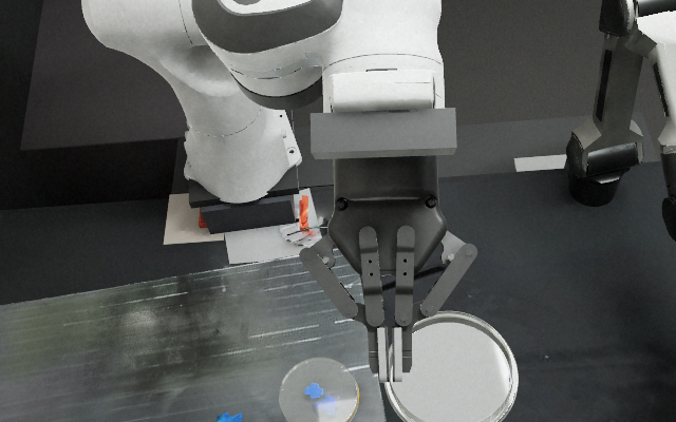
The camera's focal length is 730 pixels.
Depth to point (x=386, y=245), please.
about 51.4 cm
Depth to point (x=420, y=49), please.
about 50.2 cm
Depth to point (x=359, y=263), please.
about 51.4 cm
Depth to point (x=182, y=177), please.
about 127.7 cm
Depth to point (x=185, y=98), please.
about 97.3 cm
